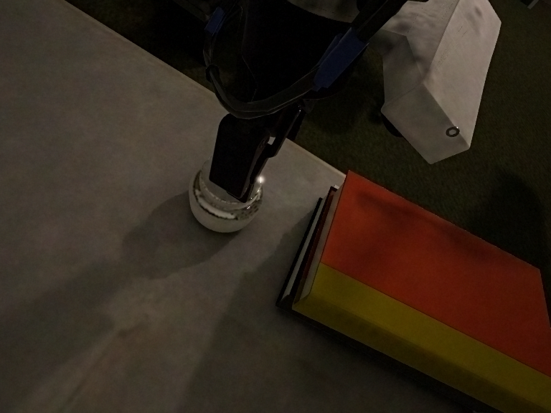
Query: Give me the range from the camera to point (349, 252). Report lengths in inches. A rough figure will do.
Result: In camera coordinates, point (349, 252) has a depth of 11 inches.
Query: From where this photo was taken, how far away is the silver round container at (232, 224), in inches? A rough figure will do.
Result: The silver round container at (232, 224) appears at a camera distance of 13 inches.
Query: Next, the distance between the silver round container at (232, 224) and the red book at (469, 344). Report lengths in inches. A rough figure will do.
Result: Taking depth into account, the silver round container at (232, 224) and the red book at (469, 344) are 9 inches apart.
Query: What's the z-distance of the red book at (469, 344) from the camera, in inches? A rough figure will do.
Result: As far as I can tell, the red book at (469, 344) is 11 inches from the camera.
